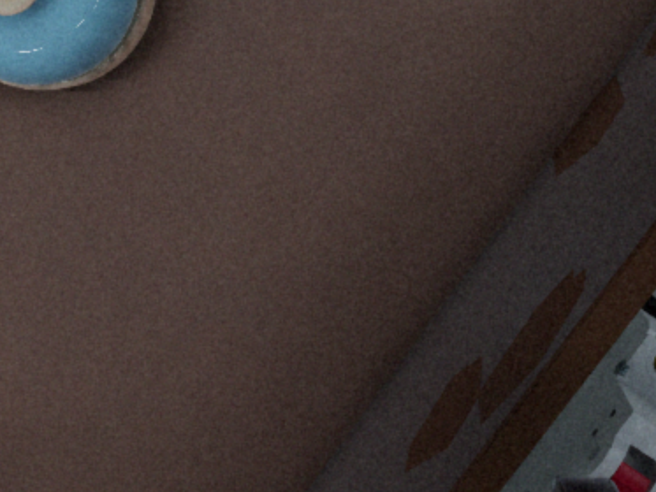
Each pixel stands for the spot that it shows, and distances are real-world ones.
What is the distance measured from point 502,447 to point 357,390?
130 mm

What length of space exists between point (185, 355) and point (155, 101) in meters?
0.080

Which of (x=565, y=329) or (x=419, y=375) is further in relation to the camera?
(x=419, y=375)

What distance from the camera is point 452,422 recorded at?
0.937ft

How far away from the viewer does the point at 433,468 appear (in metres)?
0.278

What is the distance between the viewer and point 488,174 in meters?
0.363

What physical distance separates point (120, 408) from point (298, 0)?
140 mm

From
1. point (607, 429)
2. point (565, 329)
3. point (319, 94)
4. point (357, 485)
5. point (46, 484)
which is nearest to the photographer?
point (565, 329)

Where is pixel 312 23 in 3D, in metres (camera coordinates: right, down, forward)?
(-0.005, -0.066, 0.355)

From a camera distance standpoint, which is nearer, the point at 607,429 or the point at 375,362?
the point at 607,429

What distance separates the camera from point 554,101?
0.358 meters

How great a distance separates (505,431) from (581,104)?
0.140 metres

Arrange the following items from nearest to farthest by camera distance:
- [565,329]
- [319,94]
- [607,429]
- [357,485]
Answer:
[565,329] < [607,429] < [357,485] < [319,94]

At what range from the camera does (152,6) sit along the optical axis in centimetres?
35.0

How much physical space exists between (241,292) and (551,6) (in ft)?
0.418

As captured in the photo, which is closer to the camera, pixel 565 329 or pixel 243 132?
pixel 565 329

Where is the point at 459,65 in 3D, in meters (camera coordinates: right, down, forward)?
(0.039, -0.054, 0.356)

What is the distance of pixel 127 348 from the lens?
378mm

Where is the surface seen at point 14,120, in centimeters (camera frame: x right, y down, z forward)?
(-9.5, -3.8, 36.3)

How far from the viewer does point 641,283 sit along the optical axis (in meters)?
0.244

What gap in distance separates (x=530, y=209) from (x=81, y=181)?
0.136 metres

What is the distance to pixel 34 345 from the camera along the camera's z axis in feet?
1.240

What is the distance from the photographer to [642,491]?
0.278 m
